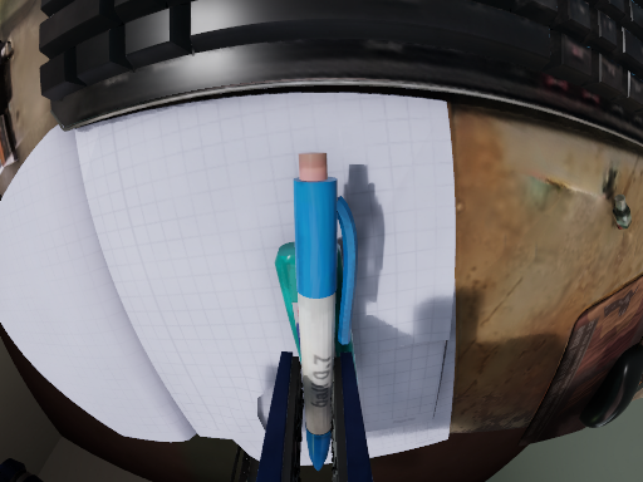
viewer distance to the surface at (137, 107) (cm) = 8
the surface at (264, 177) range from camera (cm) = 10
shallower of the small metal bolt seen at (623, 216) and the black computer mouse seen at (613, 382) = small metal bolt
the surface at (274, 276) depth from viewpoint (cm) = 11
depth of the surface at (224, 367) (cm) = 13
farther one between the surface at (178, 396) and the surface at (74, 288) = surface at (178, 396)
viewer distance to the surface at (171, 280) (cm) = 11
